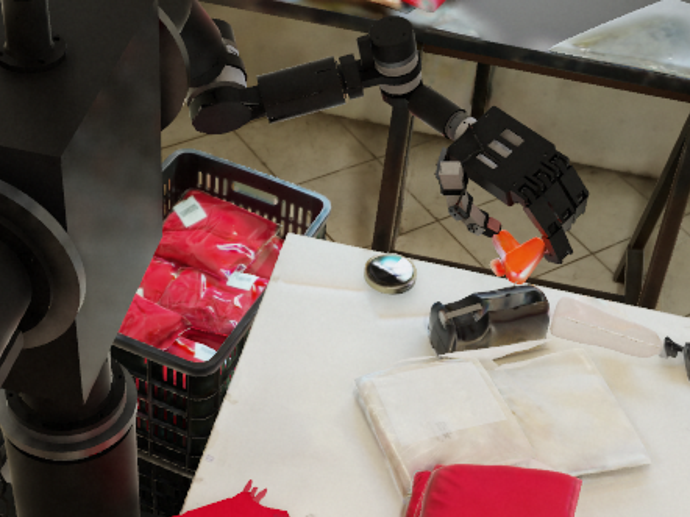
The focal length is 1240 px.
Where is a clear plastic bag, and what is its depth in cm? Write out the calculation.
Pixel: (469, 399)
Edge pixels: (387, 412), (486, 387)
Apparent span = √((486 - 387)² + (412 - 387)²) = 102 px
Actual span ≈ 15.5 cm
Distance = focal length × actual span / apparent span = 1240 × 15.5 / 102 = 188.4 cm
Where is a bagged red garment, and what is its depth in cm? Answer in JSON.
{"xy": [216, 228], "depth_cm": 257.0}
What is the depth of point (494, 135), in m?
1.87
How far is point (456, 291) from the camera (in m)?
2.09
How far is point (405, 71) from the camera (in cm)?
191.2
